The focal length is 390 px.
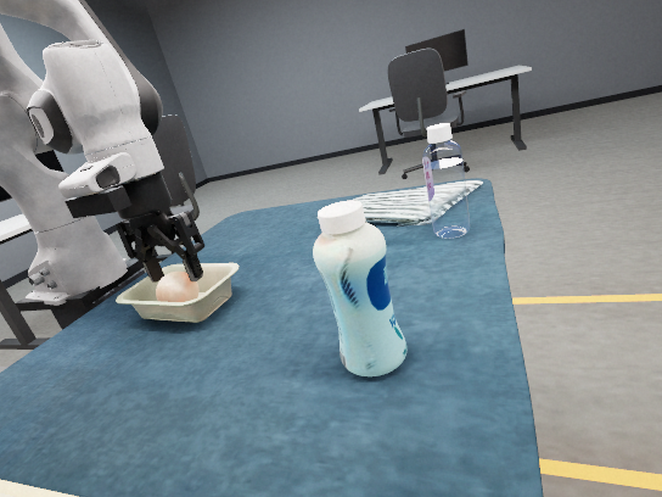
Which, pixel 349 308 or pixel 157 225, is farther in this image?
pixel 157 225

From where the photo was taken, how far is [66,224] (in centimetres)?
73.3

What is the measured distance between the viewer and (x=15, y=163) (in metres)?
0.658

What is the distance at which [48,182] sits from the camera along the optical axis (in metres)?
0.700

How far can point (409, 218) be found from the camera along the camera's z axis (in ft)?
2.369

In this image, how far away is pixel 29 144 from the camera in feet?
2.231

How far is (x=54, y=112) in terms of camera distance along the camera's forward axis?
480 mm

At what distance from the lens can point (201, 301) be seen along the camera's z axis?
55.2cm

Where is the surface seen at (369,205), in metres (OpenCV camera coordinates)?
(0.083, -0.093, 0.838)

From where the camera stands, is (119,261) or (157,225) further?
(119,261)

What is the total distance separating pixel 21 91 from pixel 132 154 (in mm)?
390

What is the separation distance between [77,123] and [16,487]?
397 millimetres

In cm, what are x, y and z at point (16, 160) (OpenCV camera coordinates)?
(-55.0, -15.5, 65.7)

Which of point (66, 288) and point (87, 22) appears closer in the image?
point (87, 22)

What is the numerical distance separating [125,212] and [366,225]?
1.158 ft

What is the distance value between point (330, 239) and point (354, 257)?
2.8 cm

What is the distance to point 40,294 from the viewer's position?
803 mm
